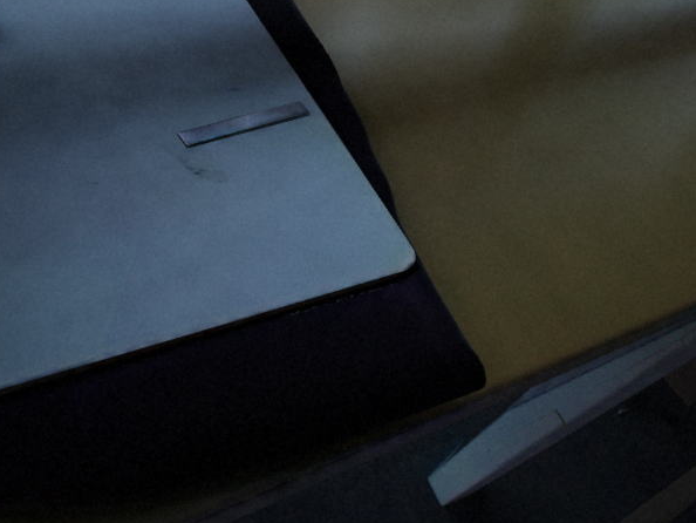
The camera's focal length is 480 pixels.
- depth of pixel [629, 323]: 8.4 inches.
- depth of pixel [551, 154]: 11.1 inches.
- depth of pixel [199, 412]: 4.9 inches.
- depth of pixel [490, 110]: 11.8 inches.
